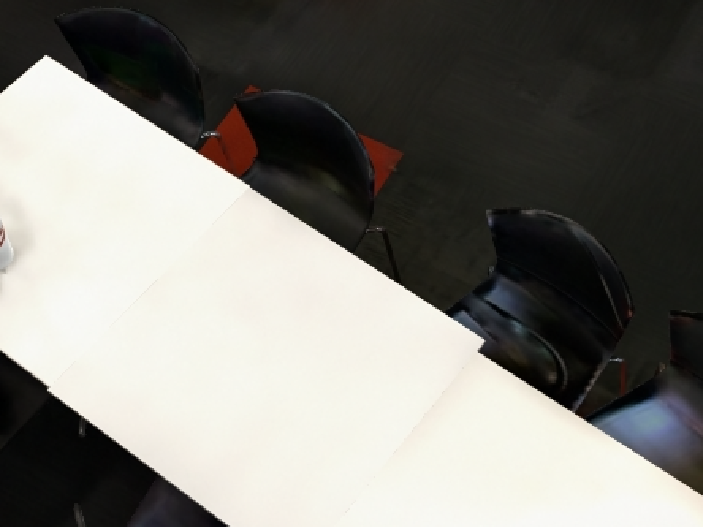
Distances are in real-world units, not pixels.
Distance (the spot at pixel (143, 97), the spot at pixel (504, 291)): 126 cm
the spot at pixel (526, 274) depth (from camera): 379 cm
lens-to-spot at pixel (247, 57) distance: 487 cm
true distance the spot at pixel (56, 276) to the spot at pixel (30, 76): 68 cm
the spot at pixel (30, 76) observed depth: 391 cm
